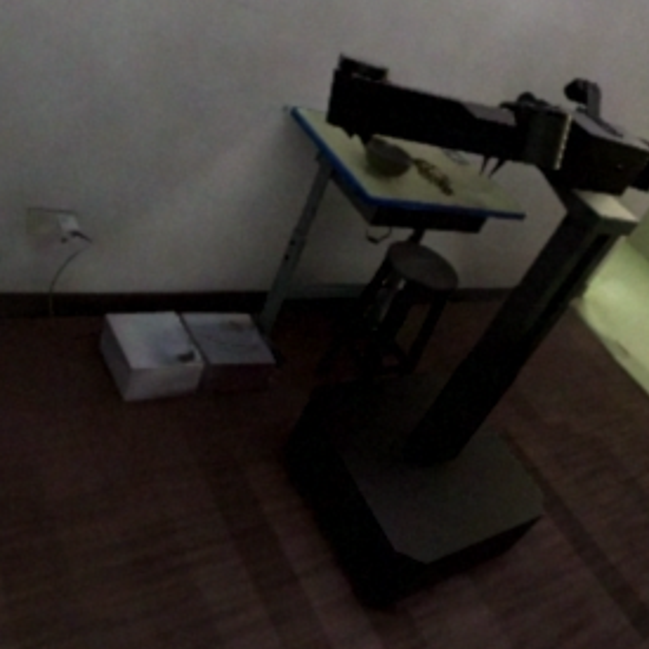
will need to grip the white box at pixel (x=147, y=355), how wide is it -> The white box at pixel (x=147, y=355) measures 0.27 meters across.
